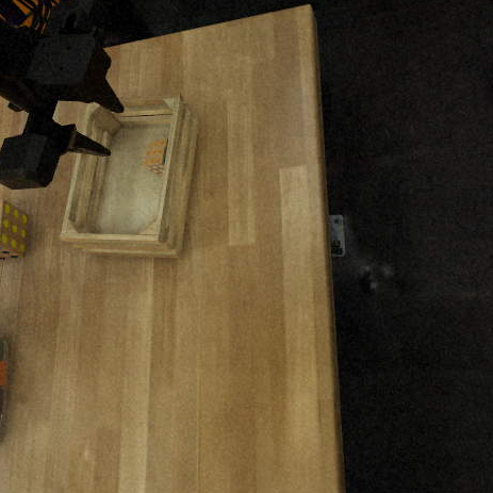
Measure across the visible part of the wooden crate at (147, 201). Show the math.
True size ≈ 17.0 cm
Edges: (119, 255), (141, 95)
Size in pixels = √((141 - 119)² + (255 - 95)²) = 162 px
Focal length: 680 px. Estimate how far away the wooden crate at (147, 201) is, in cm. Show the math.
Distance from the camera = focal length × true size / size in pixels = 680 × 17.0 / 162 = 71.4 cm
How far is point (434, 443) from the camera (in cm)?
118.6
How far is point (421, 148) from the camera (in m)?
1.384
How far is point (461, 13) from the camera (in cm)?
145.6
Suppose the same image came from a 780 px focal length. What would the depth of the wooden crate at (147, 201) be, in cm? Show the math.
Distance from the camera = focal length × true size / size in pixels = 780 × 17.0 / 162 = 81.9 cm
